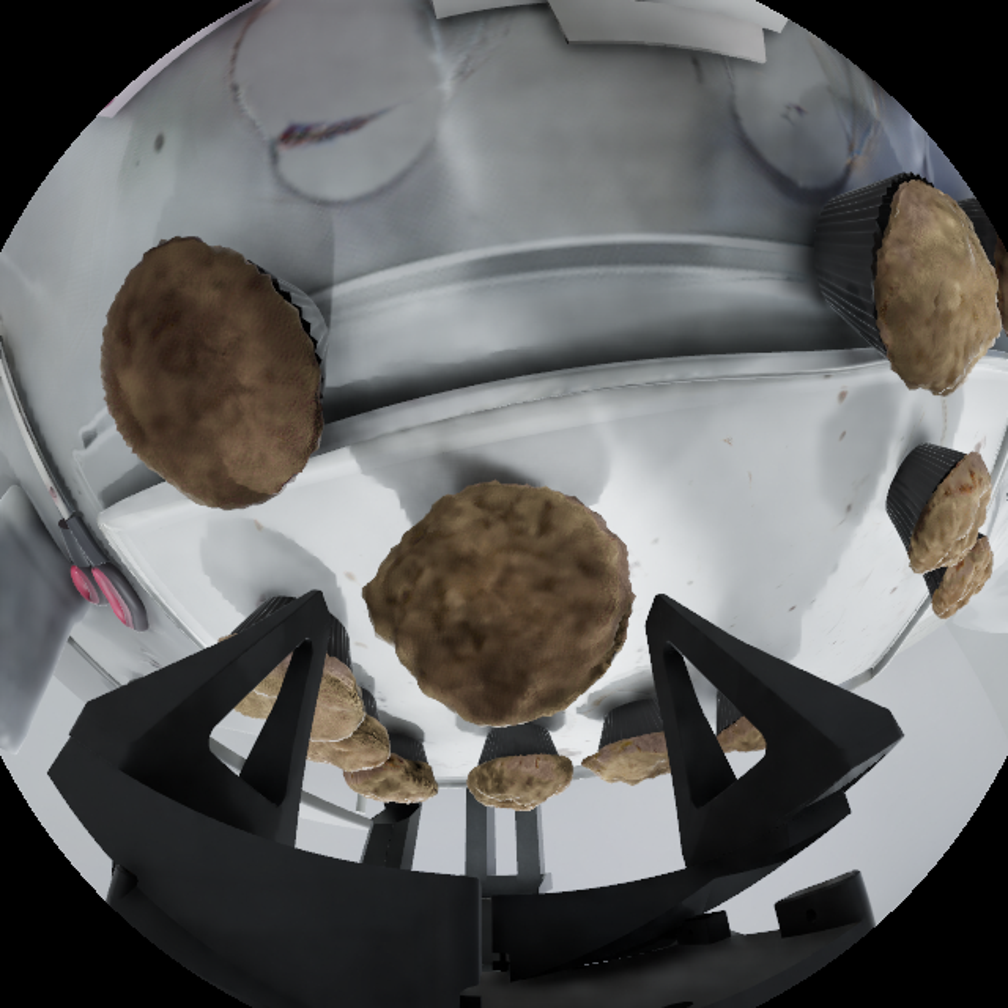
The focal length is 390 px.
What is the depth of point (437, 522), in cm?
10.9
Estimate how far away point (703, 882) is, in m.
0.048
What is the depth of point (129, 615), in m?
0.176
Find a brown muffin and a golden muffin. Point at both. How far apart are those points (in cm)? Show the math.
Brown muffin: at (511, 640), depth ≈ 9.4 cm
Golden muffin: at (844, 244), depth ≈ 6.4 cm
Gap in the image plane ≈ 14.9 cm
Depth gap = 9.4 - 6.4 = 3.0 cm
Straight-line distance = √(gap in the image plane² + depth gap²) = √(14.9² + 3.0²) = 15.2 cm
